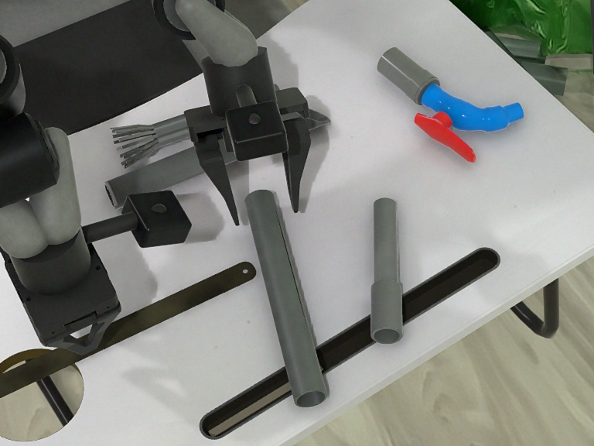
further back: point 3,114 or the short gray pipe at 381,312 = short gray pipe at 381,312
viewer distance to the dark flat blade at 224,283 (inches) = 43
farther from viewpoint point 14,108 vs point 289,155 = point 289,155
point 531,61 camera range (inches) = 61
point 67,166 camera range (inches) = 35
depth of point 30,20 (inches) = 55
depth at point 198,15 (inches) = 39
